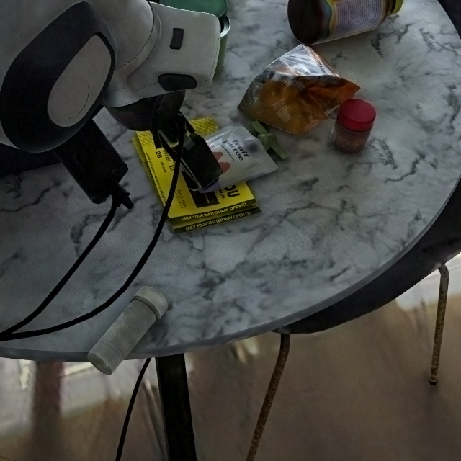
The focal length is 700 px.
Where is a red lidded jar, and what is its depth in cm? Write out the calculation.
Location: (342, 142)
Endpoints: (332, 129), (367, 141)
Apparent size = sqrt((367 - 332)**2 + (141 - 129)**2) = 37 px
True size ~ 4.5 cm
Distance = focal length * true size / apparent size = 700 * 4.5 / 37 = 85.1 cm
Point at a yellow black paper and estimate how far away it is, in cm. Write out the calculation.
Location: (227, 216)
Endpoints: (172, 227), (260, 209)
Apparent size = sqrt((260 - 172)**2 + (227 - 209)**2) = 90 px
True size ~ 10.3 cm
Distance = focal length * true size / apparent size = 700 * 10.3 / 90 = 80.1 cm
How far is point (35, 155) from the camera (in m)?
0.773
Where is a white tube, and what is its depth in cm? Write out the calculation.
Location: (114, 346)
Endpoints: (97, 368), (150, 302)
Apparent size = sqrt((150 - 97)**2 + (368 - 302)**2) = 85 px
True size ~ 7.7 cm
Distance = focal length * true size / apparent size = 700 * 7.7 / 85 = 63.4 cm
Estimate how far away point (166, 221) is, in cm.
76.2
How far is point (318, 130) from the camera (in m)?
0.883
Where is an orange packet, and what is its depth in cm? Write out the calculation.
Location: (308, 86)
Endpoints: (264, 123), (327, 64)
Apparent size = sqrt((327 - 264)**2 + (123 - 64)**2) = 86 px
True size ~ 10.4 cm
Distance = focal length * true size / apparent size = 700 * 10.4 / 86 = 84.7 cm
